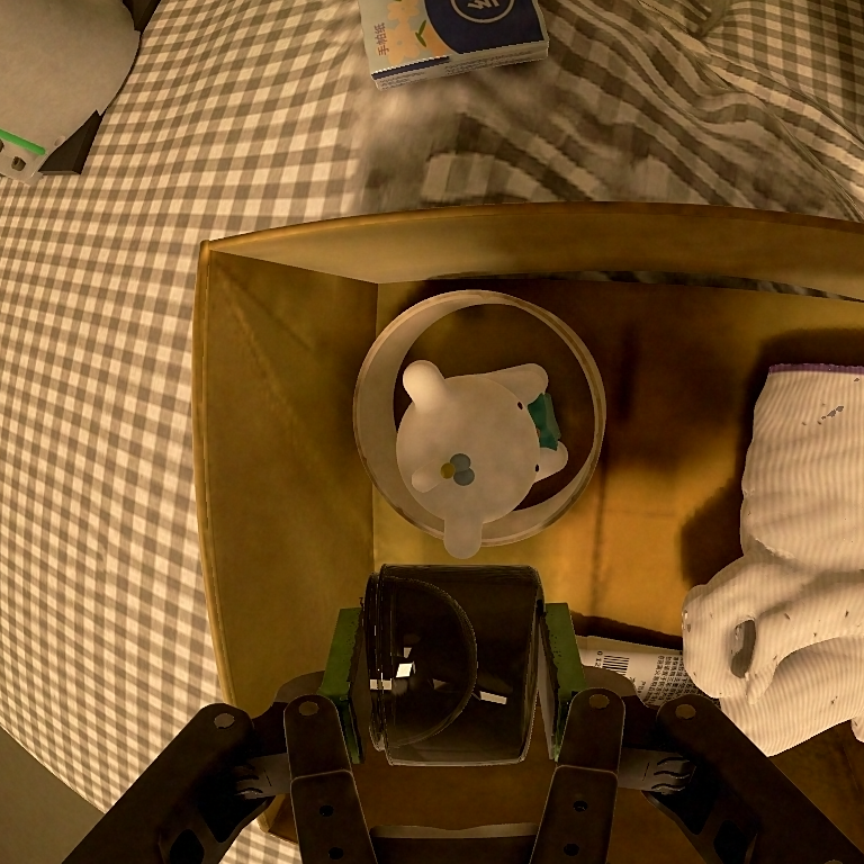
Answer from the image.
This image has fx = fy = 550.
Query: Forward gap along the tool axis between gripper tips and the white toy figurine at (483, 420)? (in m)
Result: The white toy figurine at (483, 420): 0.013 meters.
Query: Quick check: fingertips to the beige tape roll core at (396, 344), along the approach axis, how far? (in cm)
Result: About 6.3 centimeters, forward only.
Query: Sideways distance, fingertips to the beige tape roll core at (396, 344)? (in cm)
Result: My estimate is 2.0 centimeters left.
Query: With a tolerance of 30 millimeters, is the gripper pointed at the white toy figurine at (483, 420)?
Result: no
